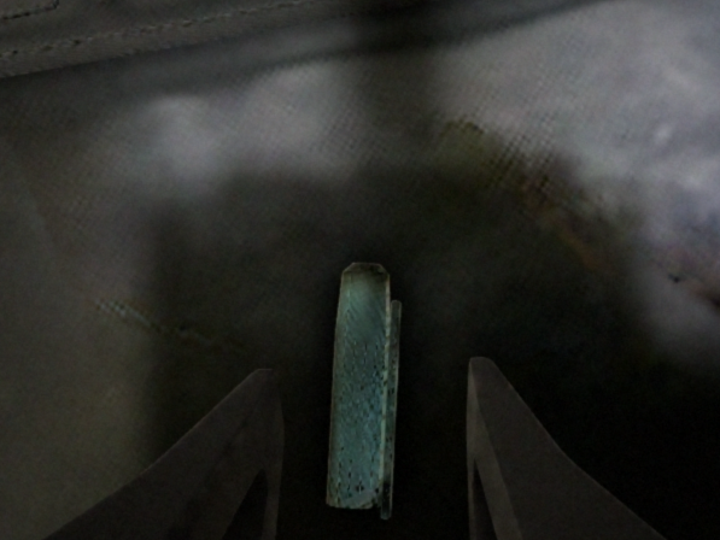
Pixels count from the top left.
Input: closest to cam between the surface at (251, 503) and the surface at (167, 146)?
Output: The surface at (251, 503) is nearer the lens.
Input: Give me the depth of the light blue pen cap at (375, 404).
Output: Maybe 15.9 centimetres.
Input: Could you check if the surface at (626, 165) is closer to the camera than 11 centimetres?
Output: no
Input: I'd like the distance from the camera to the surface at (89, 46).
Output: I'd say 17.4 centimetres.
Input: Let me know the depth of the surface at (290, 340).
Output: I'd estimate 17.2 centimetres.
